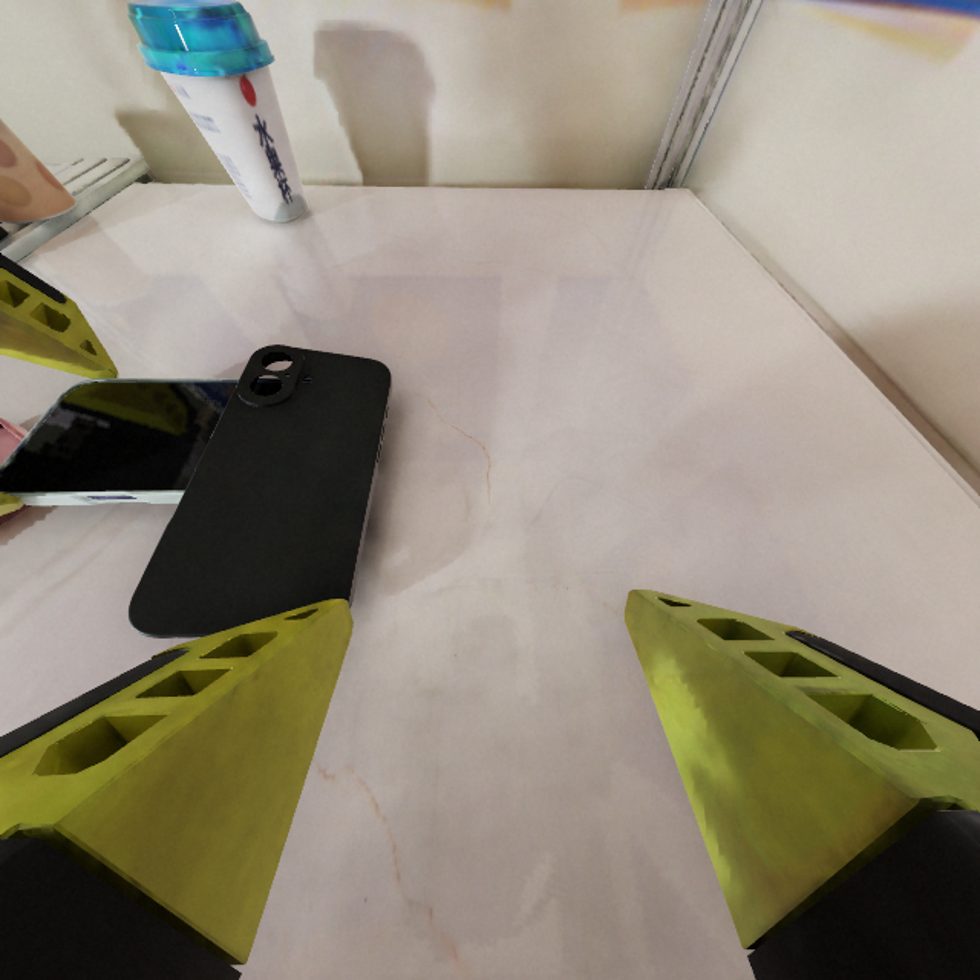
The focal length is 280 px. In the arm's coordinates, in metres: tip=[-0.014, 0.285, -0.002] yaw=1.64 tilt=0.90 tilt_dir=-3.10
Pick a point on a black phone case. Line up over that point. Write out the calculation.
Black phone case: at (264, 493)
Where the gripper would land: (486, 614)
Gap right in the image: about -0.100 m
Gap up in the image: about 0.051 m
Image right, in the arm's axes = (cos(yaw), sin(yaw)) = (cos(1.64), sin(1.64)) = (-0.069, 0.998)
Image up, in the arm's axes = (-sin(yaw), cos(yaw)) = (-0.998, -0.069)
Move = gap right * image right + gap up * image up = -0.100 * (-0.069, 0.998) + 0.051 * (-0.998, -0.069) = (-0.044, -0.103) m
New position = tip + move = (-0.014, 0.285) + (-0.044, -0.103) = (-0.058, 0.182) m
Distance to move = sqrt((-0.044)^2 + (-0.103)^2) = 0.112 m
Lined up already (within 0.02 m)? 0.112 >= 0.02, so no
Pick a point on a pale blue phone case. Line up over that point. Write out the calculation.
Pale blue phone case: at (72, 499)
Where the gripper would land: (486, 614)
Gap right in the image: about -0.193 m
Gap up in the image: about 0.053 m
Image right, in the arm's axes = (cos(yaw), sin(yaw)) = (cos(1.64), sin(1.64)) = (-0.069, 0.998)
Image up, in the arm's axes = (-sin(yaw), cos(yaw)) = (-0.998, -0.069)
Move = gap right * image right + gap up * image up = -0.193 * (-0.069, 0.998) + 0.053 * (-0.998, -0.069) = (-0.040, -0.196) m
New position = tip + move = (-0.014, 0.285) + (-0.040, -0.196) = (-0.054, 0.089) m
Distance to move = sqrt((-0.040)^2 + (-0.196)^2) = 0.200 m
Lined up already (within 0.02 m)? 0.200 >= 0.02, so no
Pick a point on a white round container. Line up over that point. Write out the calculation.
White round container: at (259, 153)
Where the gripper would land: (486, 614)
Gap right in the image: about -0.203 m
Gap up in the image: about 0.396 m
Image right, in the arm's axes = (cos(yaw), sin(yaw)) = (cos(1.64), sin(1.64)) = (-0.069, 0.998)
Image up, in the arm's axes = (-sin(yaw), cos(yaw)) = (-0.998, -0.069)
Move = gap right * image right + gap up * image up = -0.203 * (-0.069, 0.998) + 0.396 * (-0.998, -0.069) = (-0.381, -0.230) m
New position = tip + move = (-0.014, 0.285) + (-0.381, -0.230) = (-0.395, 0.055) m
Distance to move = sqrt((-0.381)^2 + (-0.230)^2) = 0.445 m
Lined up already (within 0.02 m)? 0.445 >= 0.02, so no
